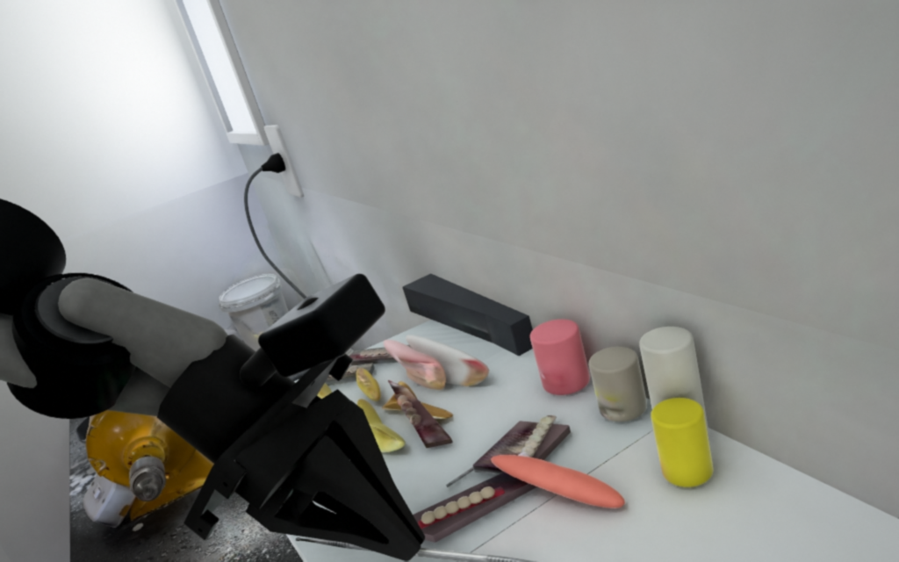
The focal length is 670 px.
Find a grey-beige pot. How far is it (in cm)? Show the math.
Pixel: (616, 371)
Endpoints: (610, 347), (625, 421)
Span in the image = sqrt((625 - 610)**2 + (421 - 347)**2) = 76 px
Real span ~ 4.9 cm
Distance from the camera = focal length * real span / span in the image = 670 * 4.9 / 76 = 43.2 cm
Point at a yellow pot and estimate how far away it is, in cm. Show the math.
Pixel: (682, 457)
Endpoints: (674, 397), (689, 487)
Span in the image = sqrt((689 - 674)**2 + (487 - 397)**2) = 91 px
Real span ~ 4.9 cm
Distance from the camera = focal length * real span / span in the image = 670 * 4.9 / 91 = 36.1 cm
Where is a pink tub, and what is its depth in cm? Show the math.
Pixel: (554, 349)
Endpoints: (551, 320), (569, 394)
Span in the image = sqrt((569 - 551)**2 + (394 - 320)**2) = 76 px
Real span ~ 5.5 cm
Distance from the camera = focal length * real span / span in the image = 670 * 5.5 / 76 = 48.5 cm
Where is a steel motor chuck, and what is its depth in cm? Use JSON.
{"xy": [151, 486], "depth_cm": 77.7}
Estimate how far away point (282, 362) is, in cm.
29.5
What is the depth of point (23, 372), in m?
0.31
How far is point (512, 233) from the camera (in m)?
0.53
